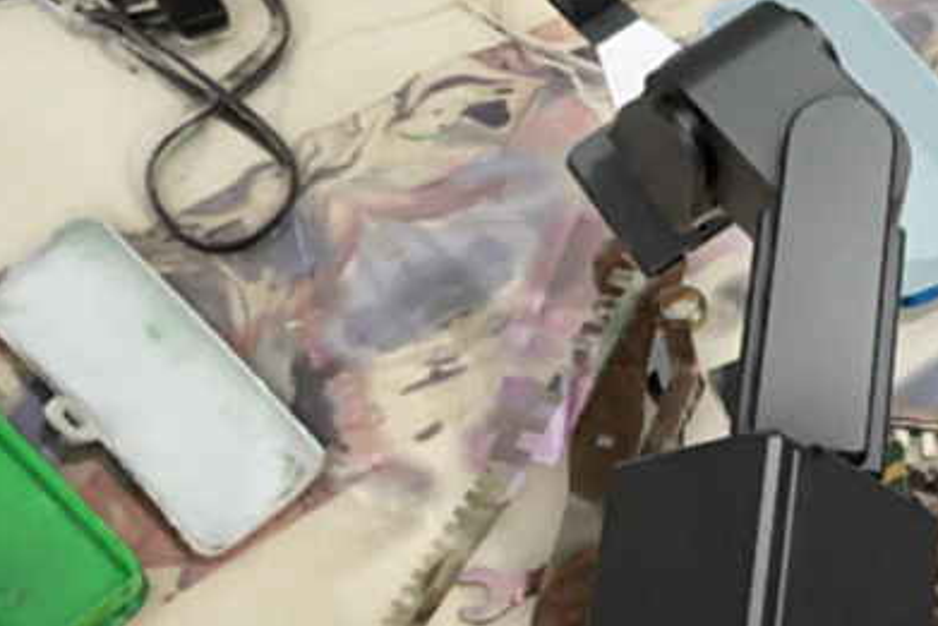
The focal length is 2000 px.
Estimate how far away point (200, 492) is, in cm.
98.4
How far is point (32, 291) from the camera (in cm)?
104.0
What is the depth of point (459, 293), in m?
1.07
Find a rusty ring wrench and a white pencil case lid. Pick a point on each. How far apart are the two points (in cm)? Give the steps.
Rusty ring wrench: pixel (665, 430), depth ≈ 101.1 cm
White pencil case lid: pixel (164, 384), depth ≈ 101.3 cm
Gap across the image ≈ 25.5 cm
Depth gap = 101.3 - 101.1 = 0.2 cm
Straight-line distance = √(gap across the image² + depth gap²) = √(25.5² + 0.2²) = 25.5 cm
